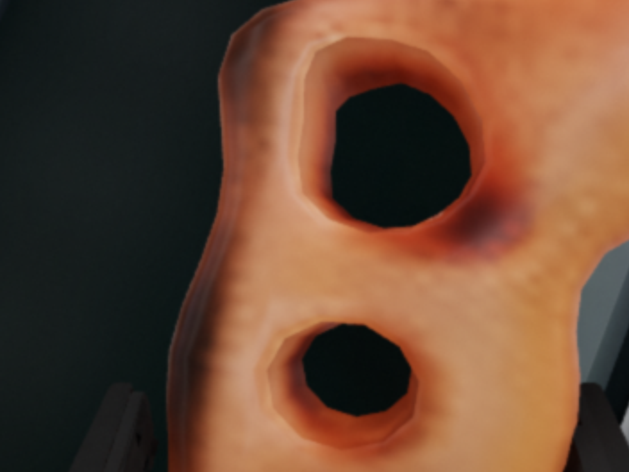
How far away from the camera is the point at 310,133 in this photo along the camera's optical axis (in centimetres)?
12.2

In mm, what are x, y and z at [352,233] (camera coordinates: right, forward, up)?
(6, 117, 0)

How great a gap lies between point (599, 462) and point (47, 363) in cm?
38.2

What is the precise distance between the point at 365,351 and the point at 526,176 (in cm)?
28.6

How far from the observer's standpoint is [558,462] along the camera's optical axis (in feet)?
0.37

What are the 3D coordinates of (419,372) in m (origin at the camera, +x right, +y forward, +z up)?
(0.016, 0.115, -0.021)

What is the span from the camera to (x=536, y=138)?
0.11 meters

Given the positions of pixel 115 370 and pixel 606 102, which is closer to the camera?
pixel 606 102

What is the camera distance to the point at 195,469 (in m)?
0.12

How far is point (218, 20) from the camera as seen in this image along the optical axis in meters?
0.45

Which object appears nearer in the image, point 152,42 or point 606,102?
point 606,102

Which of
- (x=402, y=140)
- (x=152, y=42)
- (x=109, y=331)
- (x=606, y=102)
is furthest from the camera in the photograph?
(x=152, y=42)

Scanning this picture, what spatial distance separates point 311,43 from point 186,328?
0.05 meters

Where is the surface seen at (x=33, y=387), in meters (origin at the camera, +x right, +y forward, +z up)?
(-0.158, 0.437, -0.085)

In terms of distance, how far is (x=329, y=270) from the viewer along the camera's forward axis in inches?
4.57

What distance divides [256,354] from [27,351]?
362 millimetres

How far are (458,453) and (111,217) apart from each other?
1.186 feet

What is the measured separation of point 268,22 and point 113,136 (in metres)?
0.35

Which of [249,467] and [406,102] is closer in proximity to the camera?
[249,467]

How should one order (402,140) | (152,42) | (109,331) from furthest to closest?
(152,42), (109,331), (402,140)

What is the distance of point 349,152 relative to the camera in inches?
16.09

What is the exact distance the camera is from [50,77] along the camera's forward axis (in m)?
0.47

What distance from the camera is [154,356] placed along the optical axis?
419mm
